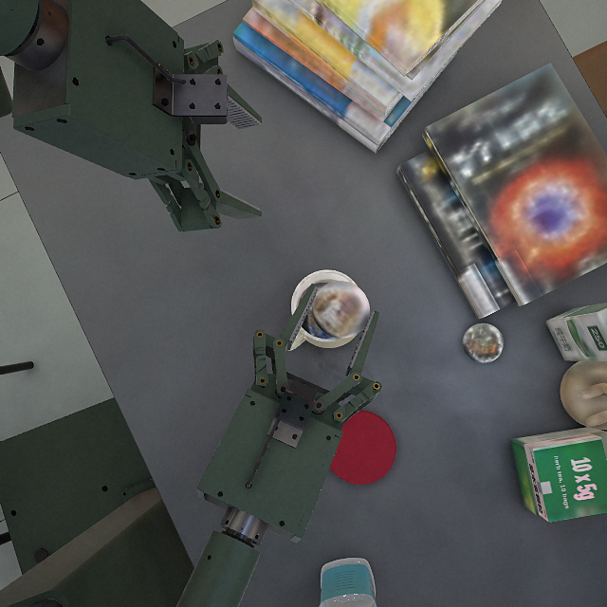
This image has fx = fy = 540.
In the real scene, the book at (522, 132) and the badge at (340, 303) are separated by 305 mm, point to point.
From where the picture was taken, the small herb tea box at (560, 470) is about 572 mm away.
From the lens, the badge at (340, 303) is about 555 mm away.
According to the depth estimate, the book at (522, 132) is 631 mm from the camera.
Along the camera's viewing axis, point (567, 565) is 633 mm out.
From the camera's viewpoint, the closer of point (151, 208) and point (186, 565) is point (151, 208).
